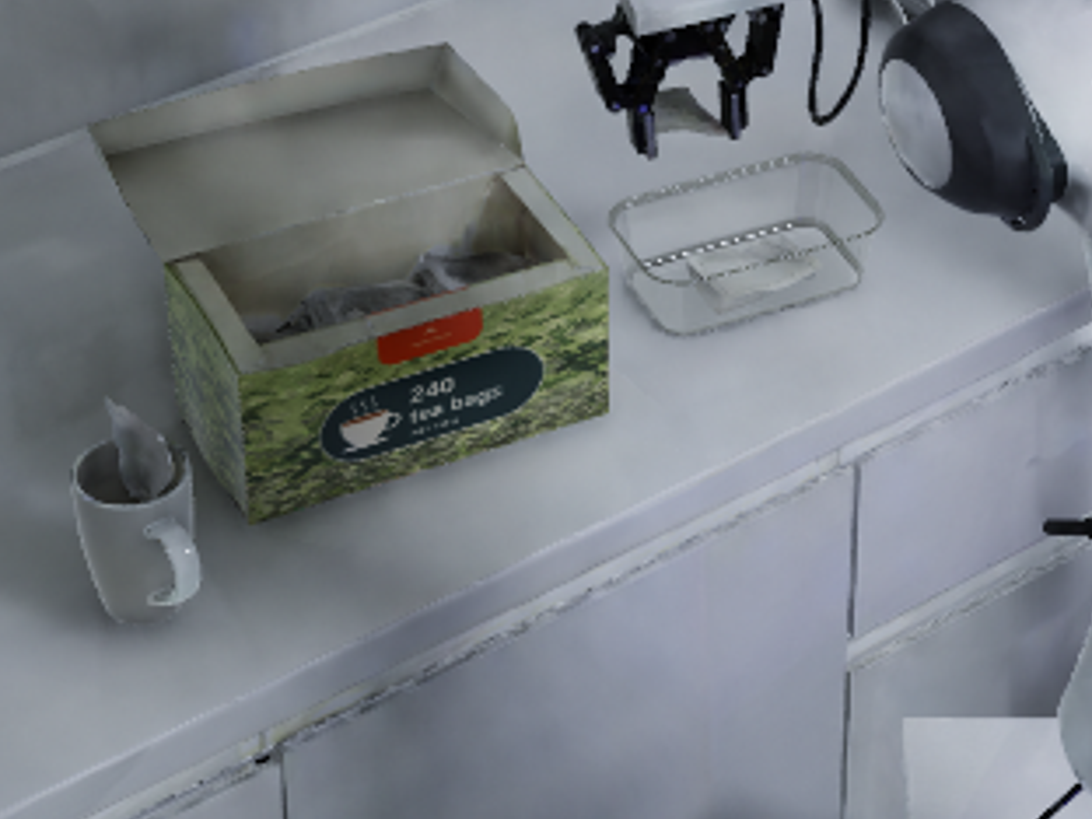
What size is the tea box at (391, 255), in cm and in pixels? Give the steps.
Physical span ≈ 26.1 cm
Opposite edges: (168, 325), (559, 203)
Apparent span = sqrt((559 - 168)^2 + (325 - 203)^2) = 410 px
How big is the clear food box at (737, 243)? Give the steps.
Physical span ≈ 18.1 cm
Opposite edges: (627, 274), (877, 205)
Apparent span = sqrt((877 - 627)^2 + (274 - 205)^2) = 259 px
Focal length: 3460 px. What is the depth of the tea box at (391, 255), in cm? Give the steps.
Distance = focal length * physical span / apparent span = 3460 * 26.1 / 410 = 220.3 cm
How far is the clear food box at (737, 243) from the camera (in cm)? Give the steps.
Distance = focal length * physical span / apparent span = 3460 * 18.1 / 259 = 241.8 cm
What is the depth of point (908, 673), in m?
2.497
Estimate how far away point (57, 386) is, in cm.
227.8
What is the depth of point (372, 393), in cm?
215.9
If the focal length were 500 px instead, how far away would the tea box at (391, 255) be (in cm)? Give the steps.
Distance = focal length * physical span / apparent span = 500 * 26.1 / 410 = 31.8 cm
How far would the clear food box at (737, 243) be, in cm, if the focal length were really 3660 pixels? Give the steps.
Distance = focal length * physical span / apparent span = 3660 * 18.1 / 259 = 255.8 cm
